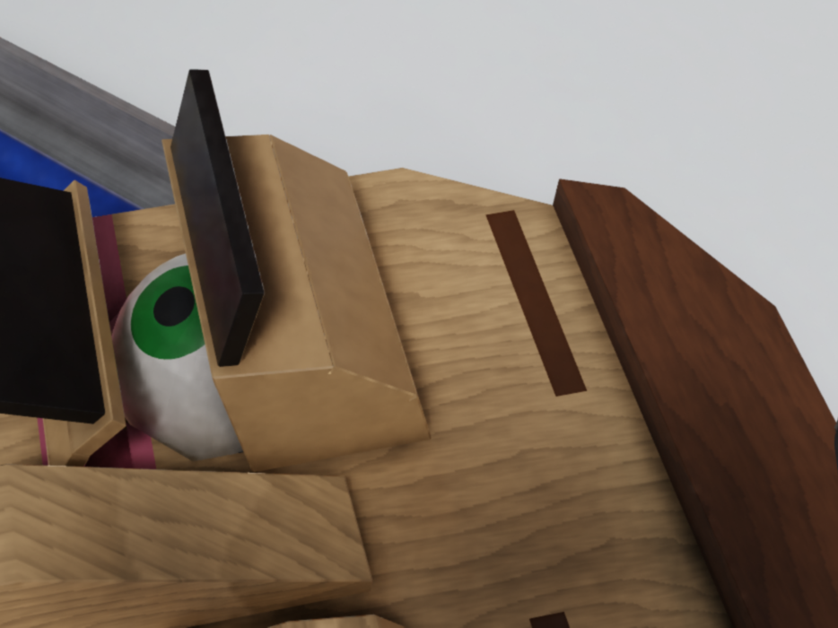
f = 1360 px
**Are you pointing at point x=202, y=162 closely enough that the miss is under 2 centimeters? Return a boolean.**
False

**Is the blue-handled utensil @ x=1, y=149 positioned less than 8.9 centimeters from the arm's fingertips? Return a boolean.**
False

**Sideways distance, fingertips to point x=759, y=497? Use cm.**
right by 7.1

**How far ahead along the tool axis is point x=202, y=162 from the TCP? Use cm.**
9.2

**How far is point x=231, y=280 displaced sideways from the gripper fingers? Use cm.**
left by 1.6

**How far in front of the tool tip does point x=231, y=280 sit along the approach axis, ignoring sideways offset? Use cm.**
6.8

